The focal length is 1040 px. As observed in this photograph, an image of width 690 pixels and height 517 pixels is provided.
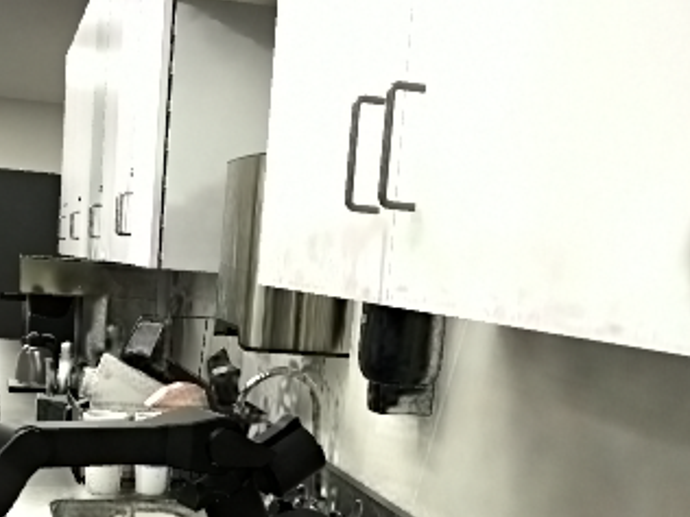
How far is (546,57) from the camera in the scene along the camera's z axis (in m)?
0.696

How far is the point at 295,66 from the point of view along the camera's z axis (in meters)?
1.258

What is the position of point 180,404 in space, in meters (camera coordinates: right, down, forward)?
(-0.352, 0.311, 2.185)

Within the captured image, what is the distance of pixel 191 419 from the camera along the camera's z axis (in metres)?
0.950

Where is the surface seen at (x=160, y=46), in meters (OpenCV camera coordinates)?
(-0.396, -0.446, 2.281)

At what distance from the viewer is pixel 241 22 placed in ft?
7.613

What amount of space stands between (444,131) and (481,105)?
63 mm

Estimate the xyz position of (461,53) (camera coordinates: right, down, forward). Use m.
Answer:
(0.087, -0.152, 0.820)

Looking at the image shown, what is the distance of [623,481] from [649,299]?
0.623 metres

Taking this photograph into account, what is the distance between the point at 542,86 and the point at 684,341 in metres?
0.227

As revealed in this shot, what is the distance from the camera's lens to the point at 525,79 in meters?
0.721

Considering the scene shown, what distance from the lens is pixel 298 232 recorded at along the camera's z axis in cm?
119.9

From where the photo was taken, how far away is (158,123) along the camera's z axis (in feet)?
7.435

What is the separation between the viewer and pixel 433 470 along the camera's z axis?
5.221 ft

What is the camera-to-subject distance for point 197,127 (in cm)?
229.2
